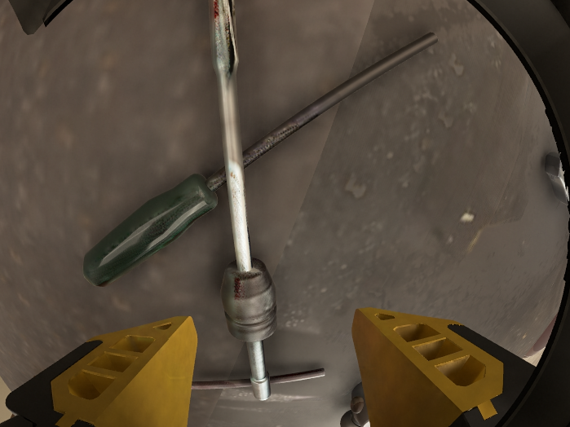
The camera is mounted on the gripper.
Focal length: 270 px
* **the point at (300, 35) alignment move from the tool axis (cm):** right: 0.9; up: 10.0
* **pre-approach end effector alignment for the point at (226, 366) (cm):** left: 2.5; down: 6.1
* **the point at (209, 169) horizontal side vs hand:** left
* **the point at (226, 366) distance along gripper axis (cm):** 2.3
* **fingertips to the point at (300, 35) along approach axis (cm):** 2.4
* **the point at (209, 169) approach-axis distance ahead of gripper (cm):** 2.3
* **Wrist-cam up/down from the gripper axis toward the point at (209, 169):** up
